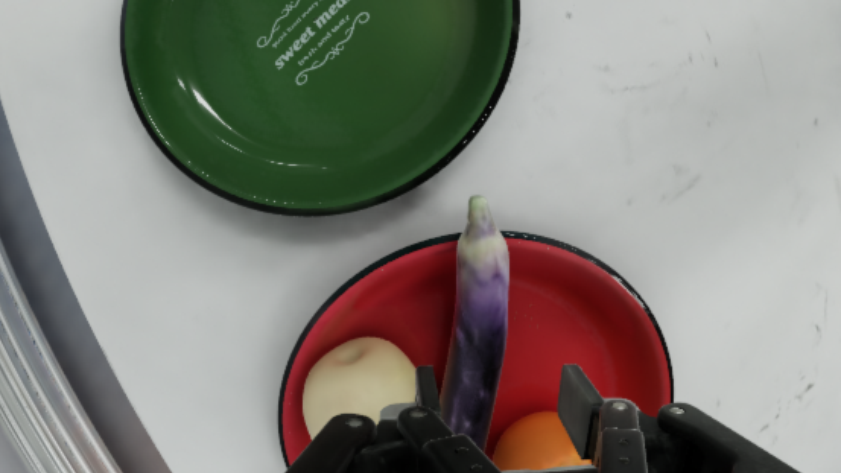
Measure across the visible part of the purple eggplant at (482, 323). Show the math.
Real span ≈ 2.9 cm
Opposite edges: (453, 320), (507, 326)
Span in the image = √((507 − 453)² + (326 − 320)²) = 54 px
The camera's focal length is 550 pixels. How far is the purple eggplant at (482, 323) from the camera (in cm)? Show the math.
Distance from the camera = focal length × real span / span in the image = 550 × 2.9 / 54 = 29.5 cm
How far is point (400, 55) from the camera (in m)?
0.29
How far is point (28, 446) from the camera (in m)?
0.41
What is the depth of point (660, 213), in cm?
31.4
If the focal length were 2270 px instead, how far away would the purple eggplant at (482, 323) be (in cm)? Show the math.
Distance from the camera = focal length × real span / span in the image = 2270 × 2.9 / 54 = 121.9 cm
